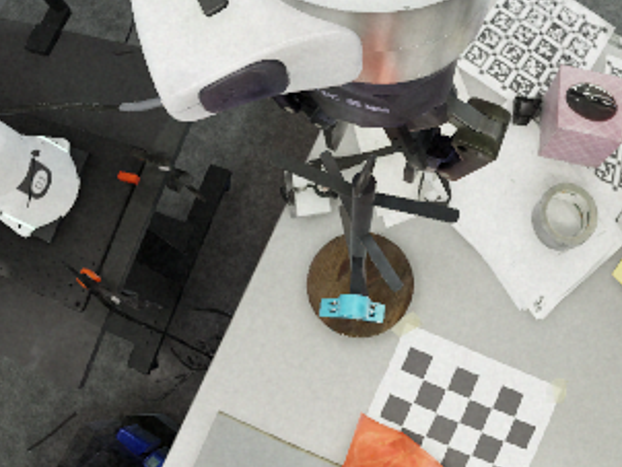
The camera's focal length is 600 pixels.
### Is the checkerboard sheet at (487, 465) nearer to the point the photo was taken from than the black stand at (375, 254)?
Options: Yes | No
No

### What distance is the surface at (188, 151) from the camera at?
Options: 0.41 m | 0.88 m | 1.85 m | 0.20 m
1.85 m

### How much distance separates the camera from the surface at (5, 289)?
Options: 0.97 m | 1.49 m
0.97 m

